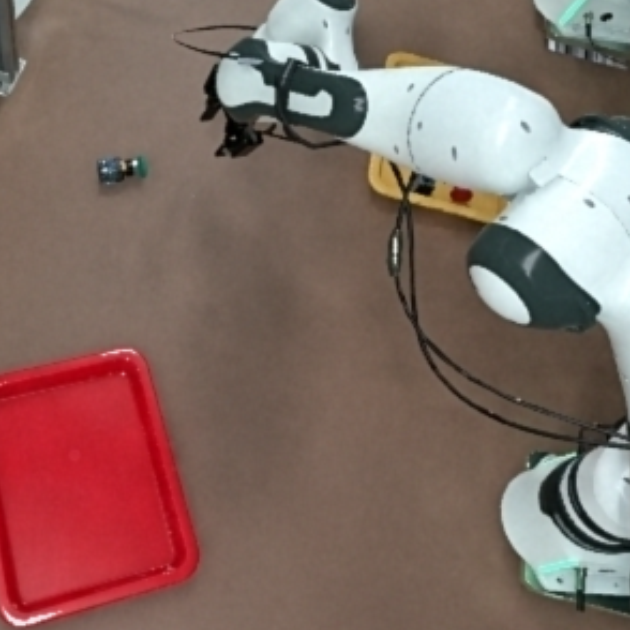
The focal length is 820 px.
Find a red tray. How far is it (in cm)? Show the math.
Position in the image: (58, 485)
Edge pixels: (43, 364), (104, 605)
Size in the image = sqrt((104 - 43)^2 + (605 - 364)^2) = 249 px
Real size: about 33.0 cm
Distance = focal length * real size / size in the image = 820 * 33.0 / 249 = 108.7 cm
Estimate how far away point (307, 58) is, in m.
0.967
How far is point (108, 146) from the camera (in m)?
1.392
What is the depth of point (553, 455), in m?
1.186
